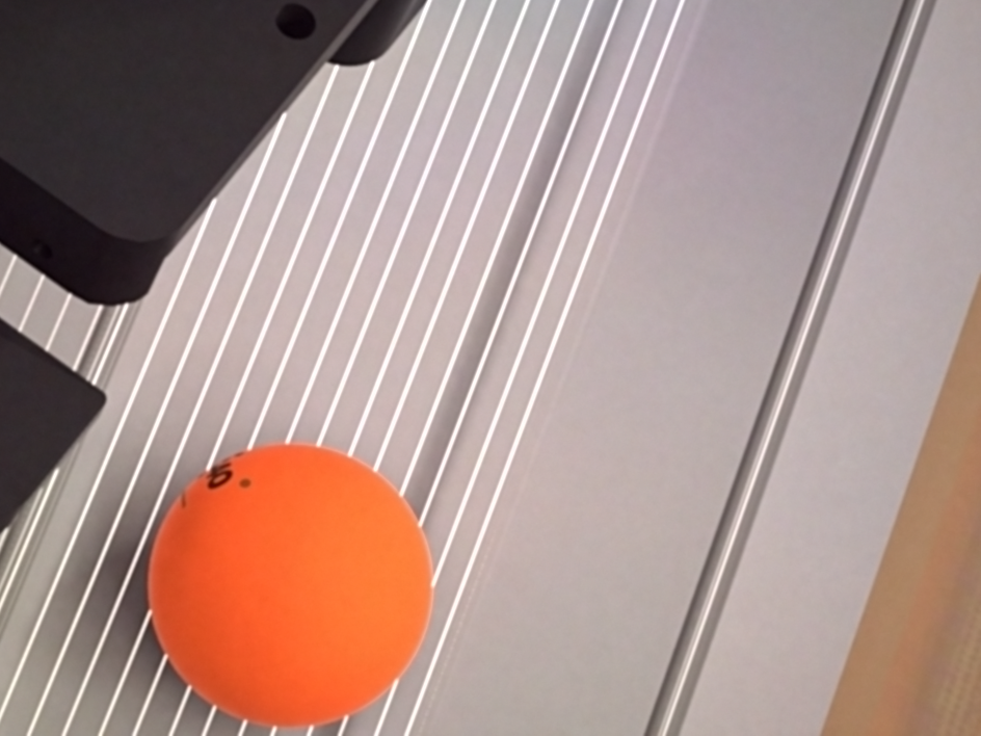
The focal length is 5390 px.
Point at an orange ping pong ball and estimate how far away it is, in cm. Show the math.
Location: (298, 561)
Edge pixels: (290, 442), (290, 727)
Size in the image = 727 − 442 = 285 px
Physical size ≈ 4.0 cm
Distance = focal length × physical size / size in the image = 5390 × 4.0 / 285 = 75.6 cm
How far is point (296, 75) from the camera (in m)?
0.504
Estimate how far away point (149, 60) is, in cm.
50.1
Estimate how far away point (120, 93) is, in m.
0.498
